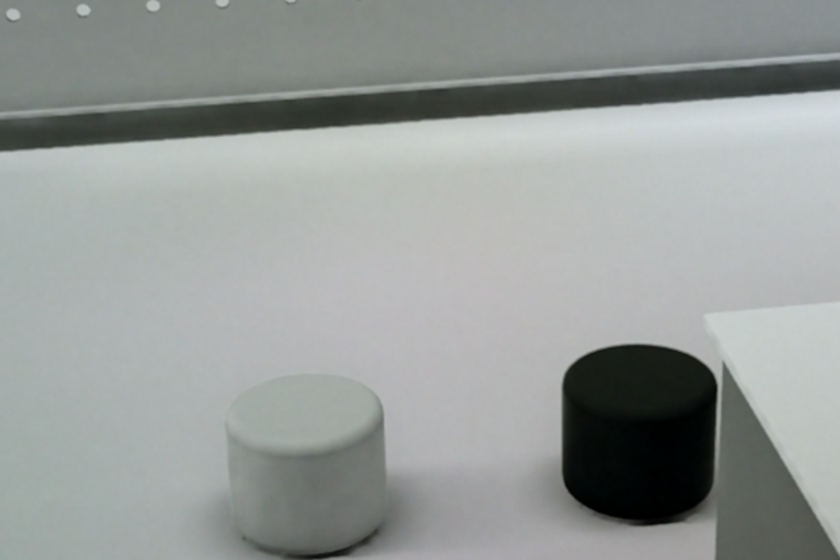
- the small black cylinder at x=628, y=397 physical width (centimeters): 4
